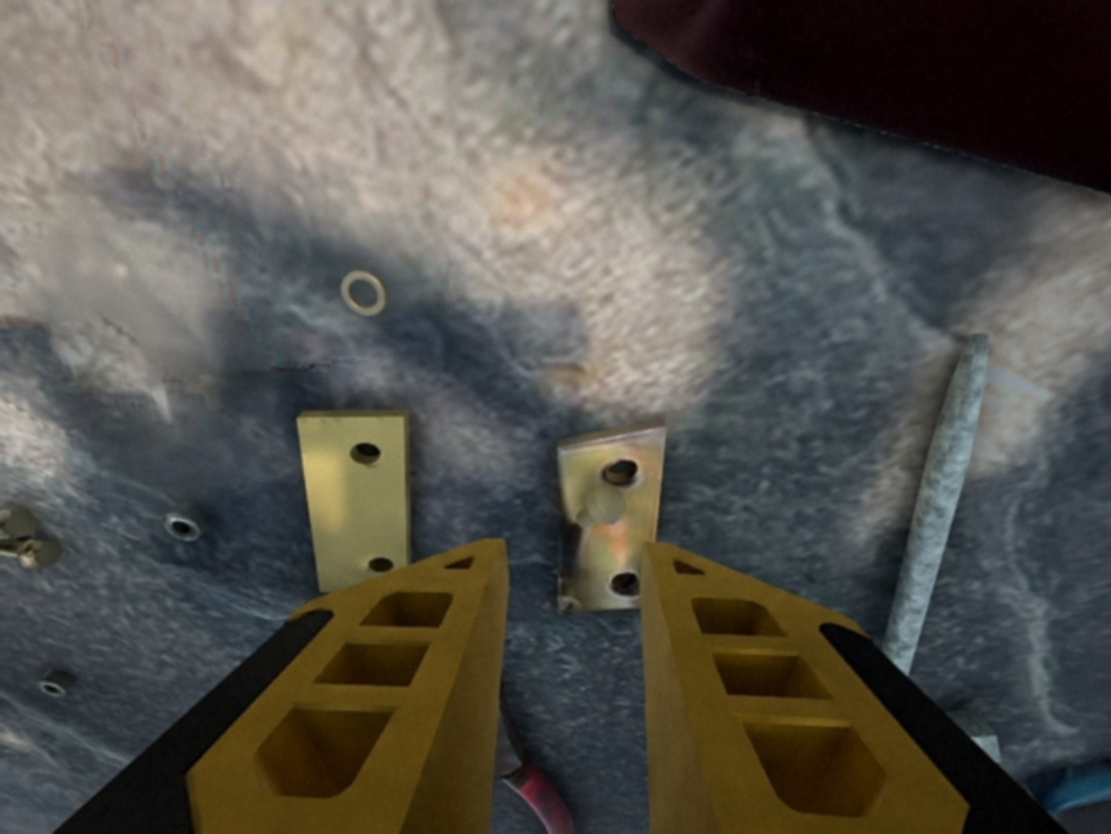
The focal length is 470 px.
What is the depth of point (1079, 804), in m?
0.178
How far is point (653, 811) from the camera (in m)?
0.071
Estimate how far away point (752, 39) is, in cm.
7.6
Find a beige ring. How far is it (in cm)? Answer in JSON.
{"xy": [371, 275], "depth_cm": 10.0}
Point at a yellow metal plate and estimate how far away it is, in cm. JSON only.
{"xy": [375, 504], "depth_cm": 12.9}
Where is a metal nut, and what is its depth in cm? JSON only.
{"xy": [184, 517], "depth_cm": 13.5}
